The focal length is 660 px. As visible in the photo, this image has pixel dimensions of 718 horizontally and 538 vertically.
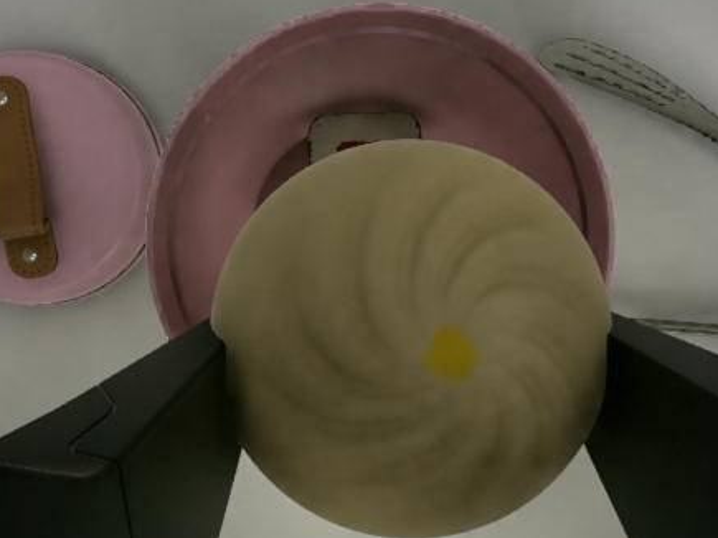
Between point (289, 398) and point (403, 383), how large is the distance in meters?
0.015

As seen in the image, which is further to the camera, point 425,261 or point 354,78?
point 354,78

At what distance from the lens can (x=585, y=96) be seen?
0.971 ft

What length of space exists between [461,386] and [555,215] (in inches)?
1.14

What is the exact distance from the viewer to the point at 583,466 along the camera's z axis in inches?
12.11

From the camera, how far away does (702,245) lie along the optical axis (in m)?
0.302

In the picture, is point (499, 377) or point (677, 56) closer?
point (499, 377)

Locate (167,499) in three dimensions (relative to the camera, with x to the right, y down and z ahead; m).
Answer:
(-0.020, 0.024, 0.070)

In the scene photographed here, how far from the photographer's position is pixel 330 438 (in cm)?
8.0

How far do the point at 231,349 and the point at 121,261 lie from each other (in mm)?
211

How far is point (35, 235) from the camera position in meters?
0.270

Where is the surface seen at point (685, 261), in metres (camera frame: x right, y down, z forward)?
(0.150, -0.003, 0.302)

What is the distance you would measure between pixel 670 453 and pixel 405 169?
4.7cm

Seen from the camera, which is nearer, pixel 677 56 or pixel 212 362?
pixel 212 362

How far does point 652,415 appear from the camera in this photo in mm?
81

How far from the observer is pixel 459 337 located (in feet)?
0.255

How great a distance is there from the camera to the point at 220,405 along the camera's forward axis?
3.42 inches

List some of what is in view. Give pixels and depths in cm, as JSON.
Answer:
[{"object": "pink lid", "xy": [71, 167], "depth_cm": 27.2}]
